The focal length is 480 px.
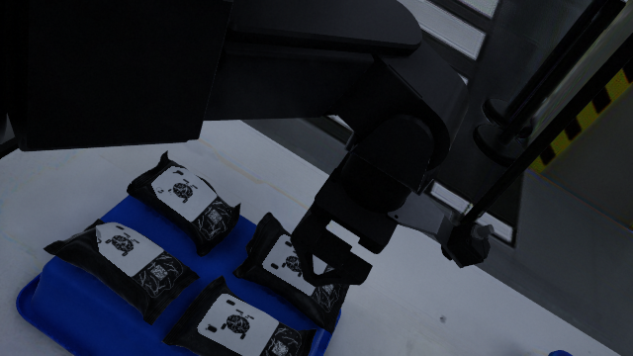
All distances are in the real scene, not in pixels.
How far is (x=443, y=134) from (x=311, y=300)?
0.278 metres

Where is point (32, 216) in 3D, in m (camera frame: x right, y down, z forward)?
(-0.345, 0.046, 0.586)

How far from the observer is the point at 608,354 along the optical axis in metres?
0.792

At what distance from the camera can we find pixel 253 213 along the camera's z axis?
71.6 centimetres

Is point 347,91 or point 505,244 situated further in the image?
point 505,244

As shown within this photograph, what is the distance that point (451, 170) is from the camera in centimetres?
232.9

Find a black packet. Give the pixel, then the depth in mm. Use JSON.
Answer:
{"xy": [119, 269], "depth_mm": 453}

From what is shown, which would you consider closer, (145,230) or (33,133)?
(33,133)

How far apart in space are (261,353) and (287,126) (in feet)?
5.560

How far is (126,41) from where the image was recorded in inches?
7.42

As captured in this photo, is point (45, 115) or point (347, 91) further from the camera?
point (347, 91)

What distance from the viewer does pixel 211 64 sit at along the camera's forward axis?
0.217 m

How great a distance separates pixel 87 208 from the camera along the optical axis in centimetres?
62.1

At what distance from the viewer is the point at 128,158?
69.8 centimetres

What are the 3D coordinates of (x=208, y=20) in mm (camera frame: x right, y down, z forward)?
(-45, -66, 202)

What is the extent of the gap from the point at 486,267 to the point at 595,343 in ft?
3.902

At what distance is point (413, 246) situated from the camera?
79.3 centimetres

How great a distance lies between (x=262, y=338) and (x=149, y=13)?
343 millimetres
